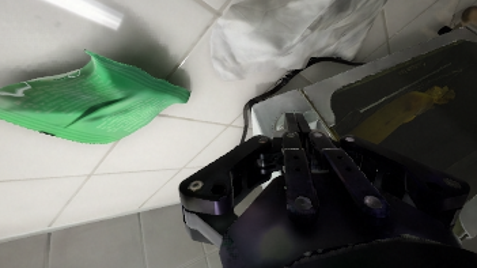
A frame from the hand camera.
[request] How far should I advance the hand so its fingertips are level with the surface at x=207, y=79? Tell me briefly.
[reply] Around 0.026 meters forward.
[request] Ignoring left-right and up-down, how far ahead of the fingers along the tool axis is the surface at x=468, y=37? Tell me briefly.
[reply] 0.135 meters along the approach axis.
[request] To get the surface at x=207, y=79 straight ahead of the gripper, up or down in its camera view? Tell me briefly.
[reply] In the picture, up.
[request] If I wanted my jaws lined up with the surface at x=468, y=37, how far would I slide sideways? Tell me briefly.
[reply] About 0.264 meters to the right, I think.
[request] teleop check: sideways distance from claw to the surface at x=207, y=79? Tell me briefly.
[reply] Maybe 0.076 meters to the left.
